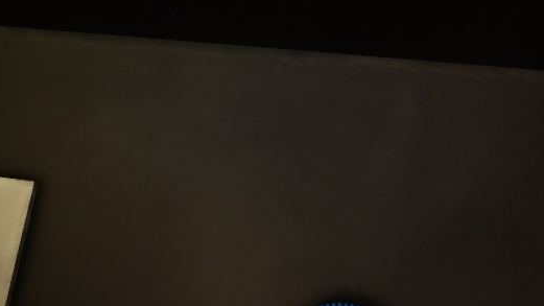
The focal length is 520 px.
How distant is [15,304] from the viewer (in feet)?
0.876

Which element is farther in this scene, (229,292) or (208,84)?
(208,84)

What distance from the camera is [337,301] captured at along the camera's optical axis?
11.07 inches

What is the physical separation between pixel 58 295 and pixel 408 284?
0.185 m

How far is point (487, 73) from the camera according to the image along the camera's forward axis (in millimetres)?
324

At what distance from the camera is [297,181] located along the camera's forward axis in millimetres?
296

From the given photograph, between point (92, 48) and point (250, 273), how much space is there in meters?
0.160

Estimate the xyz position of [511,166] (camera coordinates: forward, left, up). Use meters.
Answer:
(0.309, -0.138, -0.008)

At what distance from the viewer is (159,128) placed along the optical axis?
0.298 m

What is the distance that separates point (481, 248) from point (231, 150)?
0.490 ft

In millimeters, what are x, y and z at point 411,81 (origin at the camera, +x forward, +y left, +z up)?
(318, -84, 43)

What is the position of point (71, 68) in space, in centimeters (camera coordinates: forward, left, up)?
(30.3, 11.8, 5.0)

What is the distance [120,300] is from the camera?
27.2 centimetres

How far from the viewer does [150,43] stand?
1.021 feet

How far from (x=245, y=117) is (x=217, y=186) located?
0.144 feet

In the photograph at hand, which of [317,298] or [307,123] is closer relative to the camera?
[317,298]

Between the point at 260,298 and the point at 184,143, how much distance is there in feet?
0.311

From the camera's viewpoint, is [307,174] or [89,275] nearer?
[89,275]

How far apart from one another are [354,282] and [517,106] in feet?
0.480

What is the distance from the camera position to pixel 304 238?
28.8 centimetres

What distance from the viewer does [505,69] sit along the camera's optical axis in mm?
326
